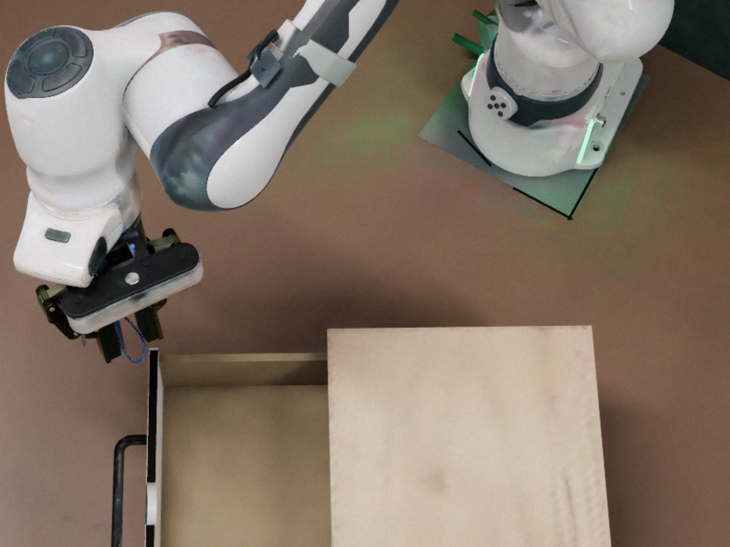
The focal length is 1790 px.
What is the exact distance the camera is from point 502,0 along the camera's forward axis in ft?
5.98

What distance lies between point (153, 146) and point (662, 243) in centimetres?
80.5

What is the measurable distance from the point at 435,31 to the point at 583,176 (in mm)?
253

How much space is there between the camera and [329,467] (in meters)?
1.75

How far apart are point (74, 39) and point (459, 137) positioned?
2.514 ft

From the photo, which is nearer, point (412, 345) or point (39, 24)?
point (412, 345)

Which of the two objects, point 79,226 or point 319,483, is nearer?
point 79,226

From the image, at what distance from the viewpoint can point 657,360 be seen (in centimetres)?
194.4

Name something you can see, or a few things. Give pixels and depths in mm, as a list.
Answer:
- wooden box (339, 473): 1657 mm

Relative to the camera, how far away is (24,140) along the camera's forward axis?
138.0 centimetres

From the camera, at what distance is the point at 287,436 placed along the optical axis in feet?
5.79

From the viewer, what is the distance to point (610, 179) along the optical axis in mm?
2039

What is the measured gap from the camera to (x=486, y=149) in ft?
6.67

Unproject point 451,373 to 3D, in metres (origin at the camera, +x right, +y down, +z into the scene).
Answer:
(0.082, 0.095, 1.704)

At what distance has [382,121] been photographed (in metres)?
2.06

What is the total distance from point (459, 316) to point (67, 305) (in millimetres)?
617

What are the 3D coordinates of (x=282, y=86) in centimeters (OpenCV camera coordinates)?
(-6.2, -14.1, 135.0)

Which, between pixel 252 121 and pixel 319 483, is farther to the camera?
pixel 319 483
